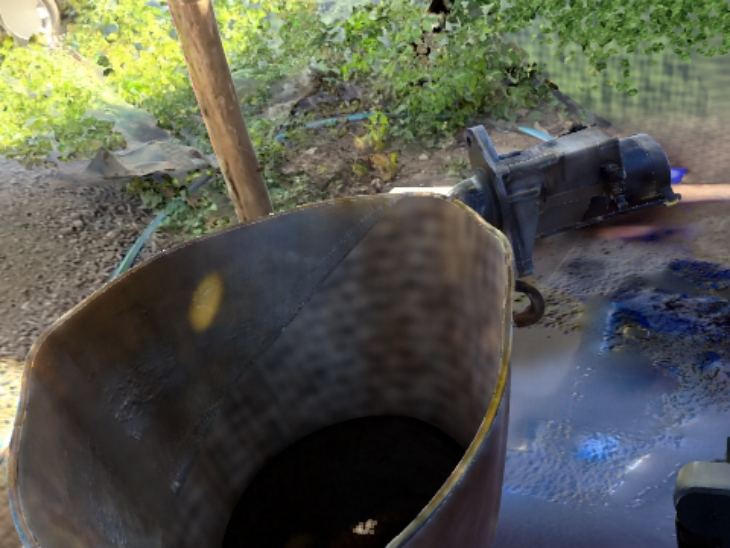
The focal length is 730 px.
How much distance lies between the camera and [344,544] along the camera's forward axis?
23.42 inches

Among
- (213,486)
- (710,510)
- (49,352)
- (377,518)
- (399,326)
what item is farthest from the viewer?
(399,326)

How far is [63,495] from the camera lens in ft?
1.497

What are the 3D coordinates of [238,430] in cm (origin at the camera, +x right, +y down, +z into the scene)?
(-12.0, 14.8, 69.5)

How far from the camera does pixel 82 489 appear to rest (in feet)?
1.592

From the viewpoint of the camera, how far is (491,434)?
396 mm

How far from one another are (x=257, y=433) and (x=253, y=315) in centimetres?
11.3

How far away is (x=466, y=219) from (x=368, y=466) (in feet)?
0.812

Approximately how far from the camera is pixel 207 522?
632 mm

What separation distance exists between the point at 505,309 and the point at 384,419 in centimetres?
32.5

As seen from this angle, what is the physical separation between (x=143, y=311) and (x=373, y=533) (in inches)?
10.62

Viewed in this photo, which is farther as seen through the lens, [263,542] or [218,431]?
[218,431]

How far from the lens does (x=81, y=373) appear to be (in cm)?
55.8

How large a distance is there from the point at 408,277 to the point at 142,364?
25.0cm

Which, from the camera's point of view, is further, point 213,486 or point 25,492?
point 213,486

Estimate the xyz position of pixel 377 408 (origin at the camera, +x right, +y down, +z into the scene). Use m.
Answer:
(0.013, 0.135, 0.736)

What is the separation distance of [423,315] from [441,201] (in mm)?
115

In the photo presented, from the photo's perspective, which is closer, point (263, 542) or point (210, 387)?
point (263, 542)

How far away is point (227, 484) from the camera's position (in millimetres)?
672

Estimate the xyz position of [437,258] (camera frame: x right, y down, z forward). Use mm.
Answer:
(65, -14, 652)

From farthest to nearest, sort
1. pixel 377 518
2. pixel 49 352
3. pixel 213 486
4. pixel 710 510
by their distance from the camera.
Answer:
1. pixel 213 486
2. pixel 377 518
3. pixel 49 352
4. pixel 710 510

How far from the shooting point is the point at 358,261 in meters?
0.714

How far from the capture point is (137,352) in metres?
0.620
